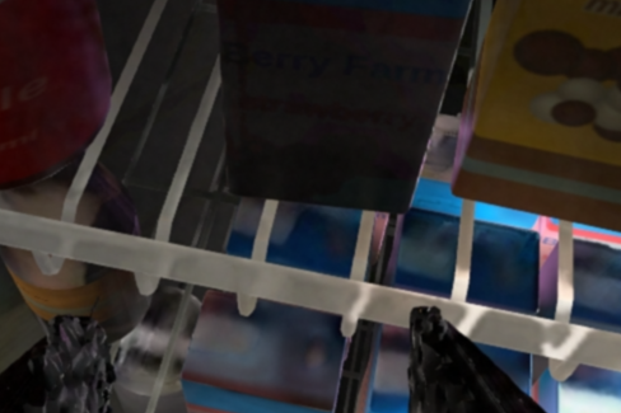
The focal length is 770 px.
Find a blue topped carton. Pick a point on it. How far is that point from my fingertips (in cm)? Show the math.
Where the fingertips would meet: at (256, 351), depth ≈ 10.1 cm
Blue topped carton: at (283, 365), depth ≈ 22.9 cm
Forward = object depth − fingertip depth = 22.9 − 10.1 = 12.8 cm
Right of the fingertips ≈ 0.3 cm
Down from the fingertips ≈ 3.2 cm
Straight-line distance = √(forward² + right² + down²) = √(12.8² + 0.3² + 3.2²) = 13.2 cm
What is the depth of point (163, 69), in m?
0.425
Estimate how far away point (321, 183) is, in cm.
16.0
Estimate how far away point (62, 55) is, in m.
0.146
